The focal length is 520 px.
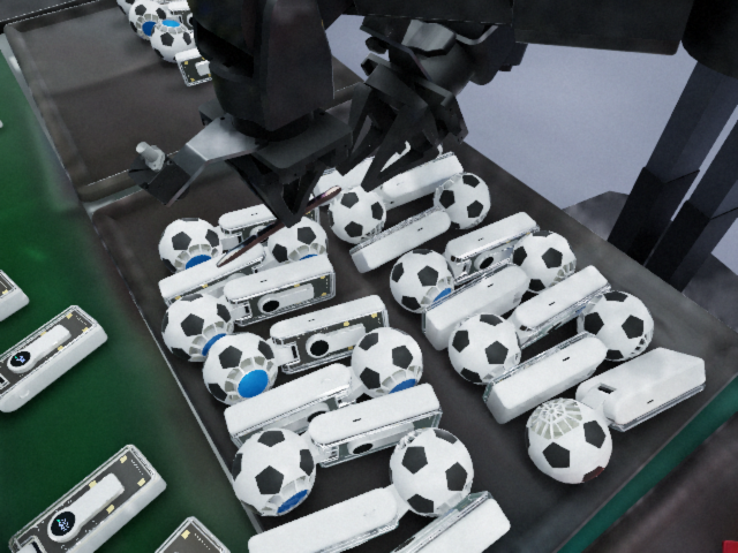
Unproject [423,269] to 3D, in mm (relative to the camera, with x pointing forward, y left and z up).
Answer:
(488, -52, 7)

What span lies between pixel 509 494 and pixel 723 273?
105.3 centimetres

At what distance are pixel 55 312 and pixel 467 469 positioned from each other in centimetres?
45.7

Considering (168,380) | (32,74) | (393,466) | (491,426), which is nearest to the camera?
(393,466)

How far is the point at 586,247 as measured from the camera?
0.58m

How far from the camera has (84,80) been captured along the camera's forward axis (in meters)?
0.83

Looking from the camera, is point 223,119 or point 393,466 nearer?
point 223,119

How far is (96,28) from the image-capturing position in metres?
0.94

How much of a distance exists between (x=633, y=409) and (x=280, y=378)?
11.92 inches

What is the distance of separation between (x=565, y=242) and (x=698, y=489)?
0.24 metres

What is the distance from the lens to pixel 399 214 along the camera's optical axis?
0.62 m

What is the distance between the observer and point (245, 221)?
552 mm

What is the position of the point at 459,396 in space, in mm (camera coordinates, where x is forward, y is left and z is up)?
(471, -83, -110)

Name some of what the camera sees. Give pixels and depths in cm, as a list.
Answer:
- soccer ball gadget (608, 313): 45.5 cm
- thin dark strip (233, 252): 41.1 cm

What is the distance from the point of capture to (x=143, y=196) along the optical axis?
636mm

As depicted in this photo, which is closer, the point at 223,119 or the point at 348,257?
the point at 223,119

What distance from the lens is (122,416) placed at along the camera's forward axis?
0.48m

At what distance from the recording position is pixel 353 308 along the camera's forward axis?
48.2cm
